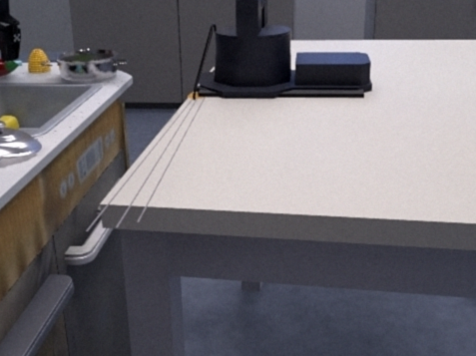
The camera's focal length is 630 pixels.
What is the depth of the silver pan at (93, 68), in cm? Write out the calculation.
Actual size ≈ 12.2 cm
Edge pixels: (42, 65), (116, 65)
Size in pixels = 116 − 42 = 74 px
Depth = focal length × actual size / size in pixels = 630 × 12.2 / 74 = 103.9 cm
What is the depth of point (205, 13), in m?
2.467
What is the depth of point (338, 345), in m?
1.158
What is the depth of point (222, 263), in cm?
52.8
